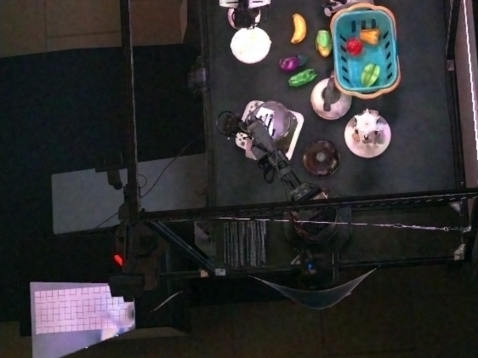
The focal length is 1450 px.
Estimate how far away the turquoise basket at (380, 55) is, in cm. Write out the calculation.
Real size ~ 28.8 cm
Opposite edges: (361, 3), (369, 98)
Apparent size = sqrt((369 - 361)**2 + (98 - 3)**2) = 95 px
Depth = focal length * real size / apparent size = 1450 * 28.8 / 95 = 439.6 cm
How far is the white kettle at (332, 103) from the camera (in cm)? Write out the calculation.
Real size ~ 12.2 cm
Opposite edges: (318, 82), (341, 116)
Apparent size = sqrt((341 - 318)**2 + (116 - 82)**2) = 41 px
Depth = focal length * real size / apparent size = 1450 * 12.2 / 41 = 431.5 cm
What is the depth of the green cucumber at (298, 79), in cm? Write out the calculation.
Real size ~ 8.5 cm
Opposite edges: (289, 84), (314, 72)
Apparent size = sqrt((314 - 289)**2 + (84 - 72)**2) = 28 px
Depth = focal length * real size / apparent size = 1450 * 8.5 / 28 = 440.2 cm
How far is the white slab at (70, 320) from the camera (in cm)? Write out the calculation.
Real size ~ 33.1 cm
Opposite edges: (31, 320), (135, 320)
Apparent size = 135 - 31 = 104 px
Depth = focal length * real size / apparent size = 1450 * 33.1 / 104 = 461.5 cm
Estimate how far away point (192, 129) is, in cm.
516.5
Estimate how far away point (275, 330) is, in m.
5.027
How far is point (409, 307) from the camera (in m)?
4.999
